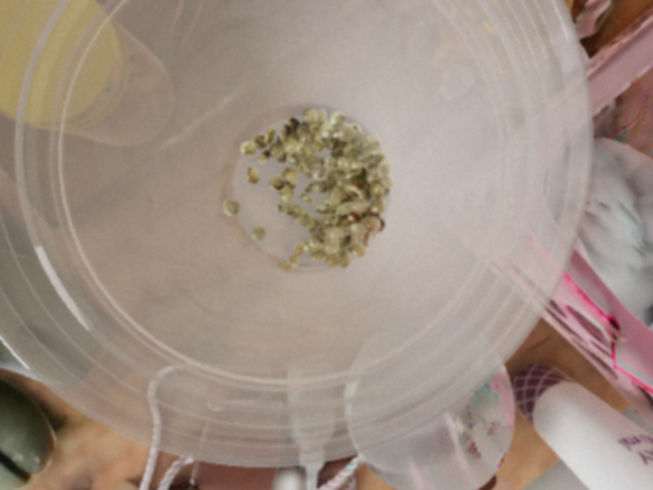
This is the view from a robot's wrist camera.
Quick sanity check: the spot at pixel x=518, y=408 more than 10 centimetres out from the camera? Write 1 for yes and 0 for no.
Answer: 1
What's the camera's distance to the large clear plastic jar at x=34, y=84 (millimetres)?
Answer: 71 millimetres.
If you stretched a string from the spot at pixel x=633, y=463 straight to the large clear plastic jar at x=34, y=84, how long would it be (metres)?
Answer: 0.281 metres.
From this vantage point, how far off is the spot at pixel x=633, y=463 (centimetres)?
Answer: 17.7 centimetres.
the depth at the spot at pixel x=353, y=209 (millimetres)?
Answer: 225 millimetres.
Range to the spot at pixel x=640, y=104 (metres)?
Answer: 0.173 metres.
